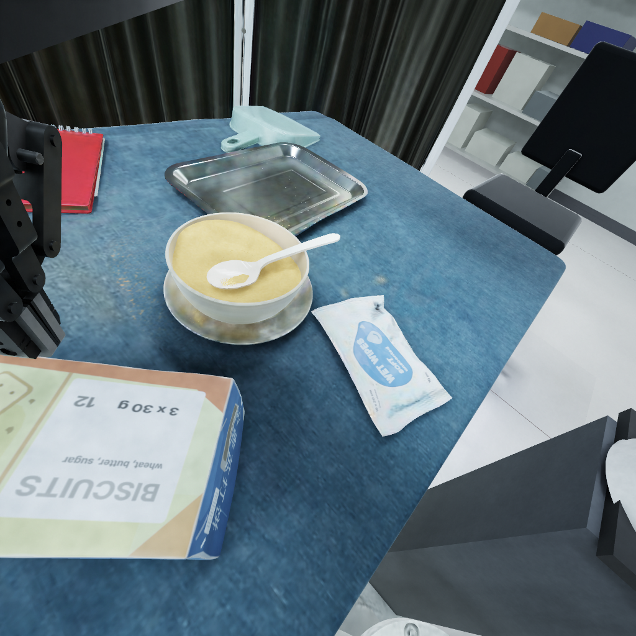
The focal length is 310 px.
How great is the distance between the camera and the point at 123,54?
52.2cm

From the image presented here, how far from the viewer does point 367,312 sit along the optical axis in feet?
1.041

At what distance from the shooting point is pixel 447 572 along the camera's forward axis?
0.425 metres

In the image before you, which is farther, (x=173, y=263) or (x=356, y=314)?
(x=356, y=314)

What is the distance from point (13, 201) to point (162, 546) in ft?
0.529

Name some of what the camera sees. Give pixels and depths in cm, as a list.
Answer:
- white spoon [219, 274]: 26.1 cm
- metal tray [282, 168]: 49.0 cm
- off-white bowl [261, 224]: 30.3 cm

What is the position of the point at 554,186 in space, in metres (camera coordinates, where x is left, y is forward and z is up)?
(-1.087, 1.407, 0.604)

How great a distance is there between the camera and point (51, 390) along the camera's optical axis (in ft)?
0.574

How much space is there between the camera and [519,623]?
364 mm

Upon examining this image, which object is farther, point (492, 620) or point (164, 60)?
point (164, 60)

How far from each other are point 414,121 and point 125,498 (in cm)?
87.8

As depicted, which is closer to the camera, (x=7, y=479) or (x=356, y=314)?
(x=7, y=479)

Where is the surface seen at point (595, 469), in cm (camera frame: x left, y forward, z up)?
(-25.5, 28.1, -13.9)

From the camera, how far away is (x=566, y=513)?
27.1 cm

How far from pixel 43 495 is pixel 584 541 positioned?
0.376 metres

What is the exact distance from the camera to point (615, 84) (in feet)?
3.843

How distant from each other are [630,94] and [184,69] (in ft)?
5.213

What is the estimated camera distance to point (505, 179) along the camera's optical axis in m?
1.460
